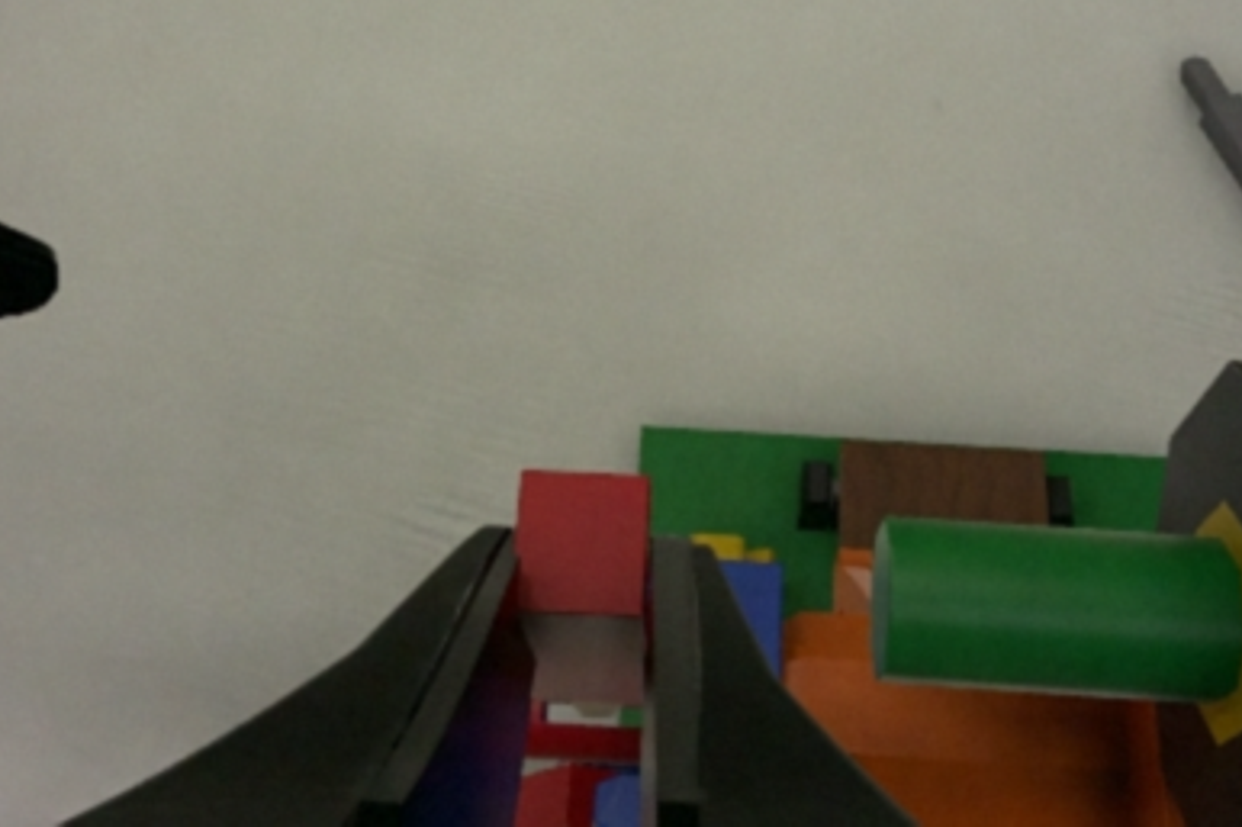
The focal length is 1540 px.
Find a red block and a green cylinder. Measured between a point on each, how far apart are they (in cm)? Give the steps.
Red block: pixel (583, 664), depth ~ 15.0 cm
Green cylinder: pixel (1121, 635), depth ~ 14.4 cm
Gap in the image plane ~ 5.1 cm
Depth gap = 15.0 - 14.4 = 0.6 cm
Straight-line distance = sqrt(gap in the image plane**2 + depth gap**2) = sqrt(5.1**2 + 0.6**2) = 5.1 cm
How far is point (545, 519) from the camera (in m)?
0.14
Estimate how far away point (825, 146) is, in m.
0.49
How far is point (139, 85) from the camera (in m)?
0.50
